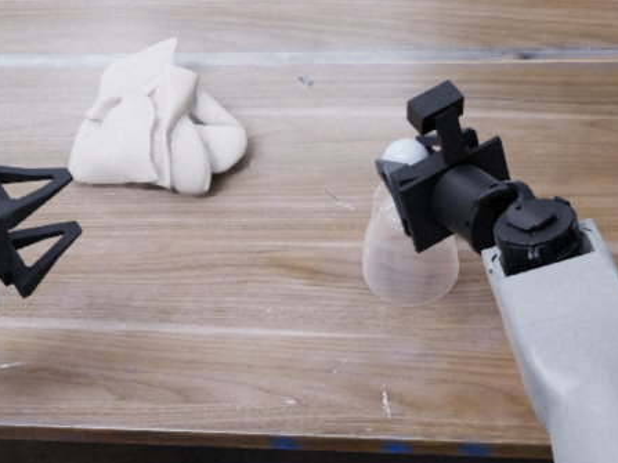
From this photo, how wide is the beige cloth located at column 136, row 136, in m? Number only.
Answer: 0.16
